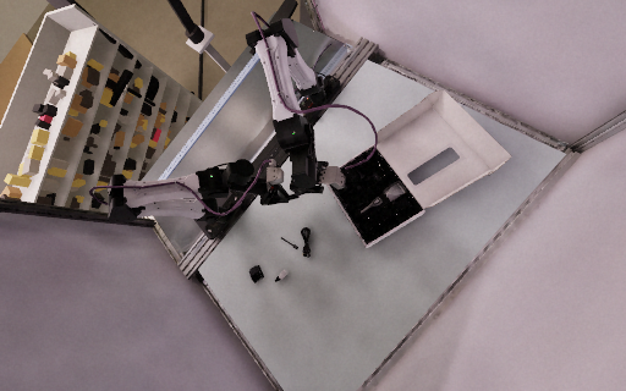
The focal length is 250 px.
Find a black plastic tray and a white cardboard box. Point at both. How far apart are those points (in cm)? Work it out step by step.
Black plastic tray: pixel (358, 177), depth ~ 82.2 cm
White cardboard box: pixel (449, 154), depth ~ 73.5 cm
Gap in the image plane ~ 26.3 cm
Depth gap = 82.2 - 73.5 = 8.7 cm
Distance = sqrt(gap in the image plane**2 + depth gap**2) = sqrt(26.3**2 + 8.7**2) = 27.7 cm
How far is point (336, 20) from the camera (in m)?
1.025
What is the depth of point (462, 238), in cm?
73.3
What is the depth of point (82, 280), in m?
0.719
